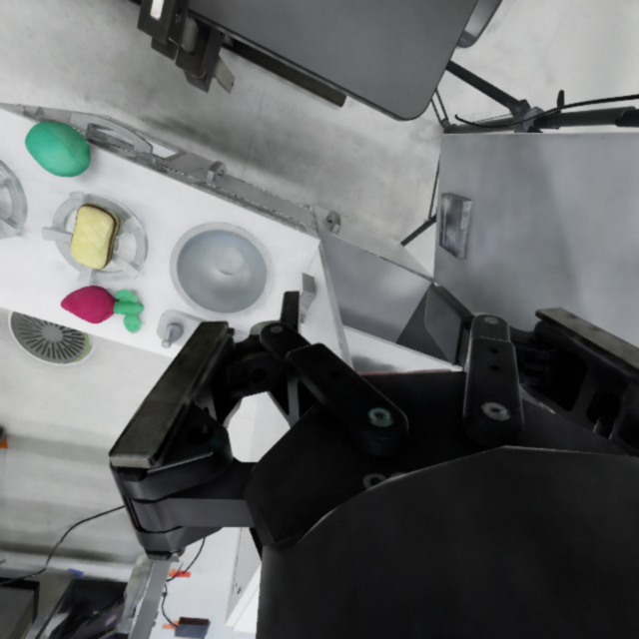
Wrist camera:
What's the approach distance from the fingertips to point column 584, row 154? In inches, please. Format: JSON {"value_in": 6.1}
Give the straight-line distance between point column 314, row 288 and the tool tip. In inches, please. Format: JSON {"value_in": 12.0}
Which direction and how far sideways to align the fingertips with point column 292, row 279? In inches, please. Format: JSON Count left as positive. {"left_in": 1.9}
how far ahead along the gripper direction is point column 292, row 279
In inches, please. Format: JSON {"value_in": 15.8}
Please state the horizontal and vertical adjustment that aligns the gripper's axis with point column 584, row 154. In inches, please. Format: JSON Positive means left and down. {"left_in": -8.2, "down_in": -2.5}
